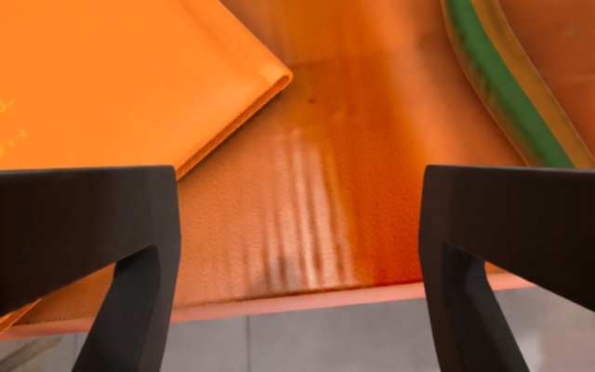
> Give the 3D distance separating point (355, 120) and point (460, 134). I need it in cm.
2.8cm.
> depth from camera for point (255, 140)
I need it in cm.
17.1cm.
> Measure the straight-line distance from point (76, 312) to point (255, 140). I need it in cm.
6.6cm.
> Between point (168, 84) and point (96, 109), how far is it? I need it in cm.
2.1cm.
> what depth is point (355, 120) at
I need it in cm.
16.7cm.
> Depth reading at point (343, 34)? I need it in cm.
17.7cm.
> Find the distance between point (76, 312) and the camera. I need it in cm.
16.6cm.
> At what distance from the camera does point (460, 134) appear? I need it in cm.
16.0cm.
